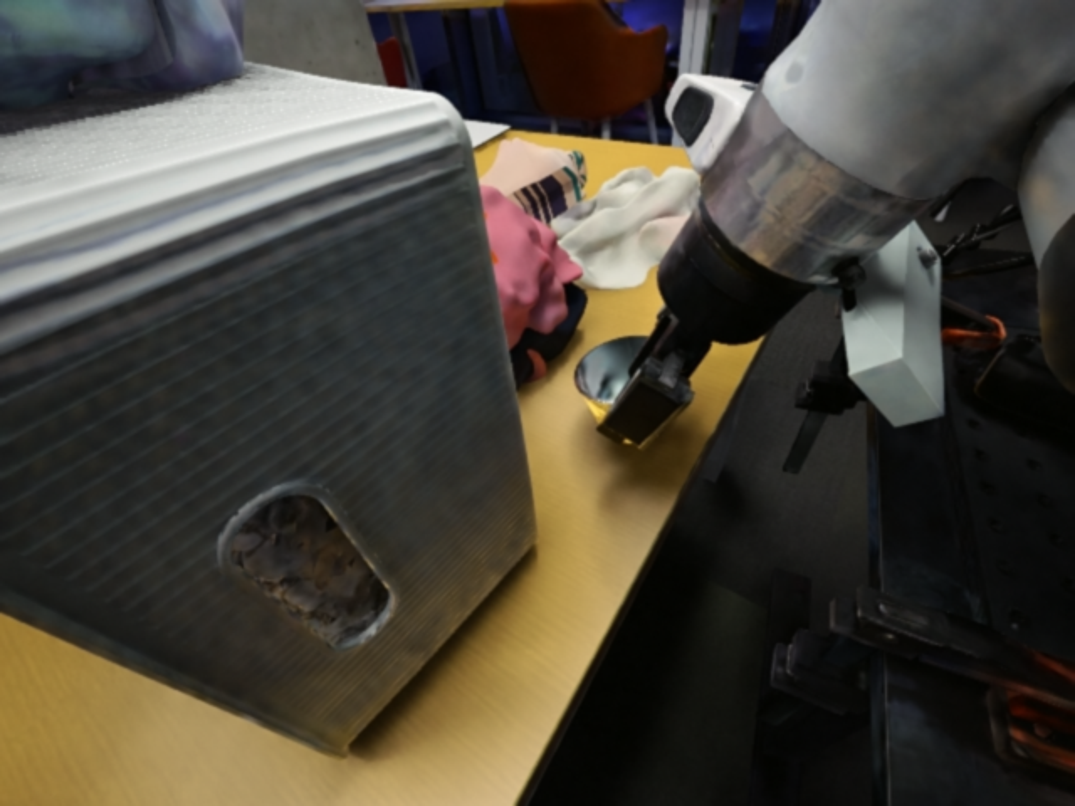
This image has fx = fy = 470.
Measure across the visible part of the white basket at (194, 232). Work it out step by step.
True size ≈ 26.0 cm
Opposite edges: (269, 65), (269, 730)
Apparent size = 730 − 65 = 665 px
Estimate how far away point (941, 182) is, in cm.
17.3
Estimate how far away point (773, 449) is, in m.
1.231
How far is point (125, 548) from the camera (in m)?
0.121
